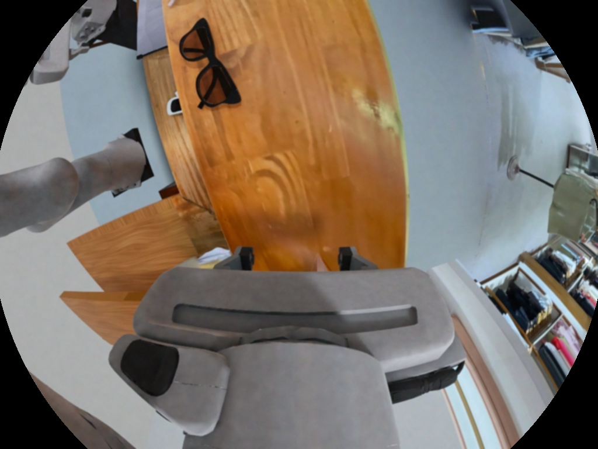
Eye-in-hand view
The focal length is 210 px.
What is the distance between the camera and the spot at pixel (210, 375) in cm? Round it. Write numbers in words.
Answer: five centimetres
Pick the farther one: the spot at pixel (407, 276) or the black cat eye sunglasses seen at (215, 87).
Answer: the black cat eye sunglasses seen at (215, 87)
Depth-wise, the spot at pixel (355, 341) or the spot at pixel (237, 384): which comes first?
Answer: the spot at pixel (237, 384)
